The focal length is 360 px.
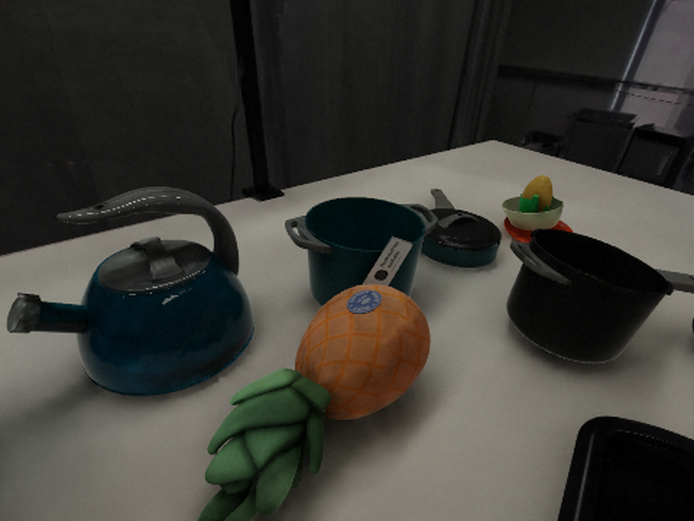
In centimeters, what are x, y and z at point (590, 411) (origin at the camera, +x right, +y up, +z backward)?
(19.2, -11.8, -26.6)

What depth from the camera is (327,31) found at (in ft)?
3.594

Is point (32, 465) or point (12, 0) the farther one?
point (12, 0)

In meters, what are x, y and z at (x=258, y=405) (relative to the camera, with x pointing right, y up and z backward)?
(-0.049, -0.082, -0.213)

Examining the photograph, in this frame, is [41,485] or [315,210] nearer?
[41,485]

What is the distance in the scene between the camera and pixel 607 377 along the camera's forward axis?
29.5cm

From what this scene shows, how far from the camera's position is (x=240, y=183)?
1116mm

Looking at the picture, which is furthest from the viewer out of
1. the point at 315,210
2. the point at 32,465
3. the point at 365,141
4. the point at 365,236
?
the point at 365,141

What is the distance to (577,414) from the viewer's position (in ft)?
0.865

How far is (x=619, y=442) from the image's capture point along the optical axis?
0.730ft

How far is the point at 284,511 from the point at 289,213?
1.283ft

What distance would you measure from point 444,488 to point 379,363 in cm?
8.9

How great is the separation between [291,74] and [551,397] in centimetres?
112.2

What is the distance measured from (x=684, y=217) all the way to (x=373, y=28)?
1.080 m

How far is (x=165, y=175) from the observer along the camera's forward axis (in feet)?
3.028

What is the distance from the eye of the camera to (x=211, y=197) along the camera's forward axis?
41.89 inches

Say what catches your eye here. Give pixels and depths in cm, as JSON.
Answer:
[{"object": "kitchenware", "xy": [162, 272], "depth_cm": 26.3}, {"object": "kettle", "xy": [190, 311], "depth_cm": 26.7}, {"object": "black saucepan", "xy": [587, 317], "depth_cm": 26.6}, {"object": "cookware", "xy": [467, 232], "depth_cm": 43.6}, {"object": "orange plush toy", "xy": [353, 356], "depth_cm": 21.9}]

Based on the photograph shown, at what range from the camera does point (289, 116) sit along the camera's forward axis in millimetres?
1174
